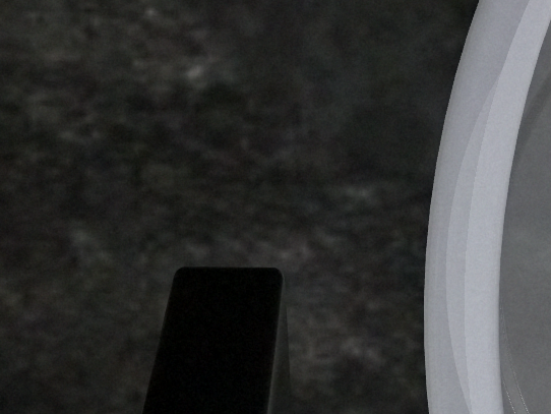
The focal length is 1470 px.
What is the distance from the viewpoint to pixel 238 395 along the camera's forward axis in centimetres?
8.4

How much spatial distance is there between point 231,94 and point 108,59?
14 millimetres

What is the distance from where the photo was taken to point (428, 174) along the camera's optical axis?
0.168m

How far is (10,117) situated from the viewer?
16.6cm

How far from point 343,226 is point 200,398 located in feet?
0.278

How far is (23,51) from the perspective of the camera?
166 mm

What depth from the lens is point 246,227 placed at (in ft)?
0.547

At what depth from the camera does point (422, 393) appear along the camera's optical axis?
16.7 centimetres

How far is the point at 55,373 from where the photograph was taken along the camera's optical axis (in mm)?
166

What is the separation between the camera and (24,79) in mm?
166

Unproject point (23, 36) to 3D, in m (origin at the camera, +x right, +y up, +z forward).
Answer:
(-0.028, 0.019, 0.166)

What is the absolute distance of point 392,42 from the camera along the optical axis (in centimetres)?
16.8

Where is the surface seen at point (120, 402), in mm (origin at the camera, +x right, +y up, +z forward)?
(-17, -22, 166)

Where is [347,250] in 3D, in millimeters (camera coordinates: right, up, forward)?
(8, -5, 167)
